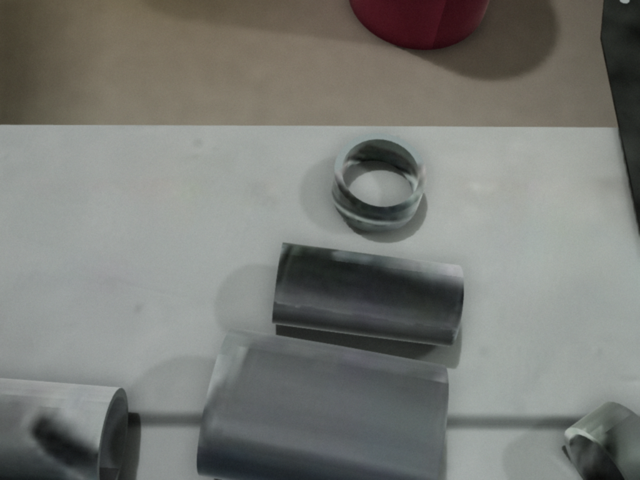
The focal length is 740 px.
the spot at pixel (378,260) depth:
7.6 inches
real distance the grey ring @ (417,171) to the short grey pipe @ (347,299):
2.0 inches
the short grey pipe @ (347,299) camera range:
7.4 inches
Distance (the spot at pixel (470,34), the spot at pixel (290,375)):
20.4 inches
